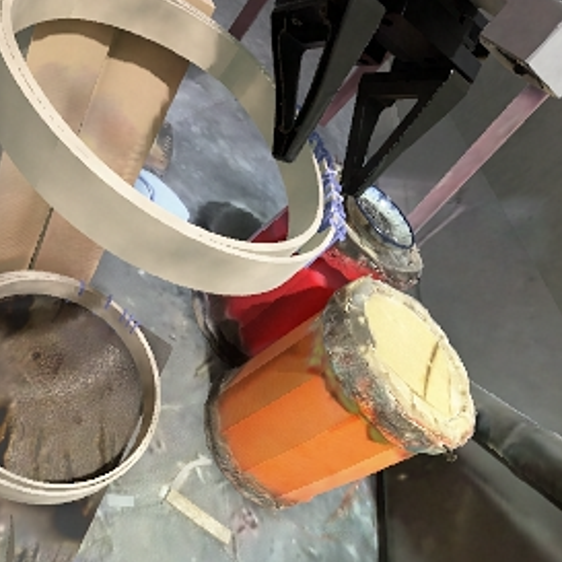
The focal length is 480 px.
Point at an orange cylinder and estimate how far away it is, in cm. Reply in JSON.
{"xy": [309, 435], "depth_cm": 47.0}
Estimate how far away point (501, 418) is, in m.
0.534
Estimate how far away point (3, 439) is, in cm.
34.4
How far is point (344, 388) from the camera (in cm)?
43.0
